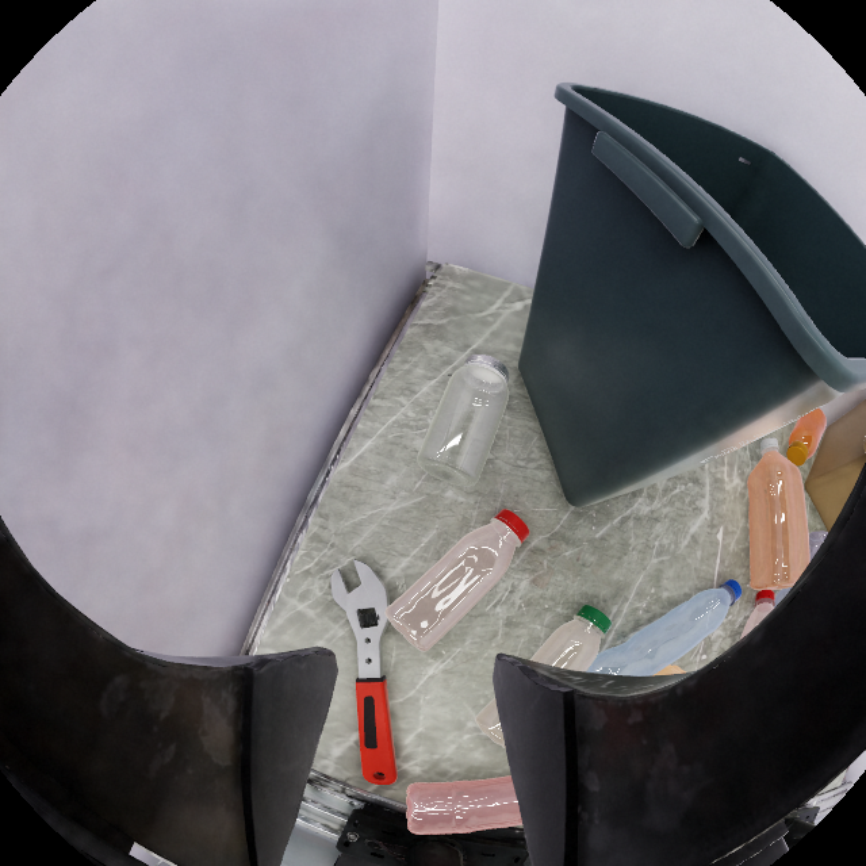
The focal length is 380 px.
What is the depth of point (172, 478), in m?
0.21
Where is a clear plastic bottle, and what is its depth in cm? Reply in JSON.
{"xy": [448, 455], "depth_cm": 36.1}
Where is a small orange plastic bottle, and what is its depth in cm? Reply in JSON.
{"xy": [813, 430], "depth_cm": 39.6}
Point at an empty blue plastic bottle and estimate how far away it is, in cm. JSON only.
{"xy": [661, 646], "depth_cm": 29.6}
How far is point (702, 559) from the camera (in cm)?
38.0
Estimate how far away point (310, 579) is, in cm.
37.1
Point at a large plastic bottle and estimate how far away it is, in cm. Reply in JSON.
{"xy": [790, 539], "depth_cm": 31.2}
